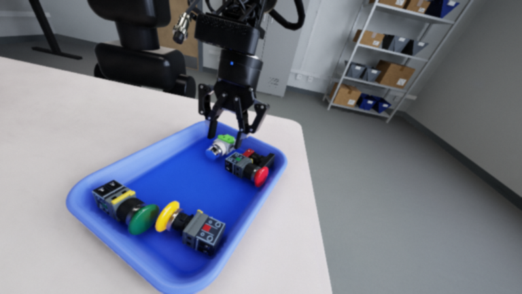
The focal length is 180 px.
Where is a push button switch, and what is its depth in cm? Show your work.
Location: (196, 235)
Edges: (161, 212), (220, 241)
Apparent size = √((220 − 161)² + (241 − 212)²) = 66 px
True size ≈ 7.8 cm
Depth = focal length × true size ÷ apparent size = 180 × 7.8 ÷ 66 = 21.3 cm
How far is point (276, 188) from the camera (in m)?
0.329
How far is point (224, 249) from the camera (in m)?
0.200
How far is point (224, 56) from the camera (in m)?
0.283
